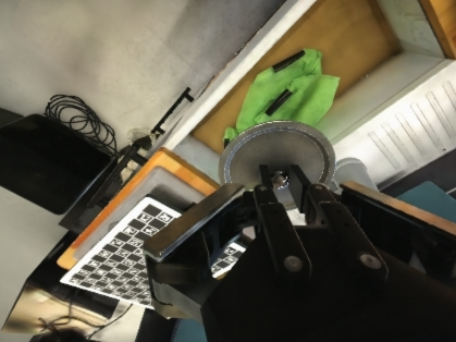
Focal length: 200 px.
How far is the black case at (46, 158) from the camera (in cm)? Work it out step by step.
Real size ≈ 36.5 cm
Opposite edges: (25, 199), (64, 126)
Apparent size = √((64 − 25)² + (199 − 126)²) = 83 px
Distance = focal length × real size / apparent size = 200 × 36.5 / 83 = 88.0 cm
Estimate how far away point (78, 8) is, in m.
0.672
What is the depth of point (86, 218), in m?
0.840
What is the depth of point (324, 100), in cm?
27.9
